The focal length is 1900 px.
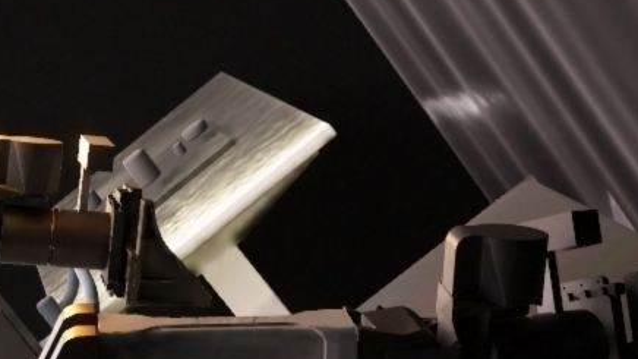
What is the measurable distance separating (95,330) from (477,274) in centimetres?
27.1

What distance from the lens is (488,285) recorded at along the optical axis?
134.7cm

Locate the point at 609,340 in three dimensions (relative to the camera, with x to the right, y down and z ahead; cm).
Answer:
(21.3, 11.8, 139.9)

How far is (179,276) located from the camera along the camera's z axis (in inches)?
72.34

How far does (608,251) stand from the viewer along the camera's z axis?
6.385ft

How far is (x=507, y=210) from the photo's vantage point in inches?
88.93

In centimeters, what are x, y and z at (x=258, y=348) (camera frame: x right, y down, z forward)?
(-4.2, 11.7, 133.1)

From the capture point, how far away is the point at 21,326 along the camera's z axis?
3151mm

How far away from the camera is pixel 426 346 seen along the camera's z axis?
52.69 inches

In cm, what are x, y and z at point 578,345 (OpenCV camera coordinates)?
(18.9, 12.0, 138.5)

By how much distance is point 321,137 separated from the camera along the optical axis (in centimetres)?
326.7

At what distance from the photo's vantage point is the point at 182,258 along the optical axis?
3.245 meters

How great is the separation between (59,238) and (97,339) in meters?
0.543

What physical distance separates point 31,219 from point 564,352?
25.23 inches

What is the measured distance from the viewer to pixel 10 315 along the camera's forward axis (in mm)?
3115
